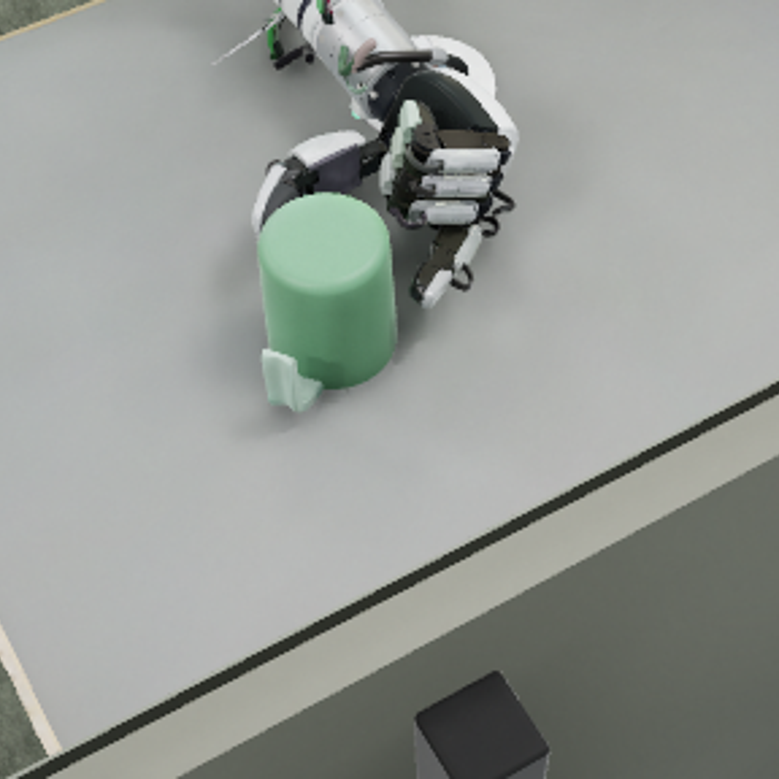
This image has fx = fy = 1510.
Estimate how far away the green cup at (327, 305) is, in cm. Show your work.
True size ≈ 12.8 cm
Edges: (322, 192), (331, 389)
Size in the image = √((331 - 322)² + (389 - 192)²) = 197 px
Distance = focal length × true size / size in the image = 1510 × 12.8 / 197 = 98.1 cm
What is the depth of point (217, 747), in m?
0.329
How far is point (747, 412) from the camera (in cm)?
37.5
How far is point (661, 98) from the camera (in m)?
1.123
